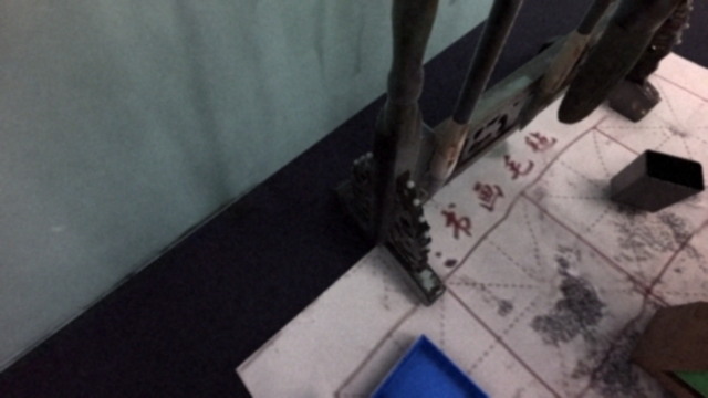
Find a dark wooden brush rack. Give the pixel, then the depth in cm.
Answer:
[397, 233], 19.3 cm

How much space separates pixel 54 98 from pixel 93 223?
0.291 ft

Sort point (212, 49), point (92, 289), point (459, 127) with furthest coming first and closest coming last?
point (92, 289) → point (212, 49) → point (459, 127)

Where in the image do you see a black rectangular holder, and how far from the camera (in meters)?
[663,174], 0.234 meters

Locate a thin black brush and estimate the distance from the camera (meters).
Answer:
(580, 33), 0.152 meters

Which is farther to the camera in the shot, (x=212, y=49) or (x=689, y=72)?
(x=689, y=72)

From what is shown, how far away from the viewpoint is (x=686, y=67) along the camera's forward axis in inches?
12.40

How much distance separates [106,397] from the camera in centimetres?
21.1

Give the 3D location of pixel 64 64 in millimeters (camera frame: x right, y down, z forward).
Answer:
(-128, -60, 142)

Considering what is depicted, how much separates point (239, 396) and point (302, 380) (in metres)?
0.042

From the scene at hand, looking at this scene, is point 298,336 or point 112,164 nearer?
point 112,164

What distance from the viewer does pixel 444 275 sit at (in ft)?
0.767

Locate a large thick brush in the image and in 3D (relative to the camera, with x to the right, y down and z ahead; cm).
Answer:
(578, 101), at (14.3, -6.3, 20.4)

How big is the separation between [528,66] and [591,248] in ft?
0.484

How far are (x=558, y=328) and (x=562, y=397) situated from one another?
40mm

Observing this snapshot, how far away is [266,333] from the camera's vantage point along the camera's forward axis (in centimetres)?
22.4

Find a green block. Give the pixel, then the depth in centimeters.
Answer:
[693, 380], 17.5 centimeters

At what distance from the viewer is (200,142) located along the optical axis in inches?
8.63

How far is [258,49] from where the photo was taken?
0.664ft

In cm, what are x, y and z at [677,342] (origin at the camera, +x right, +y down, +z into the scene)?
(17.9, 7.9, 17.6)

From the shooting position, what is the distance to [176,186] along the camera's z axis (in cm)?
23.0

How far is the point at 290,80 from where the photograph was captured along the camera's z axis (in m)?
0.238
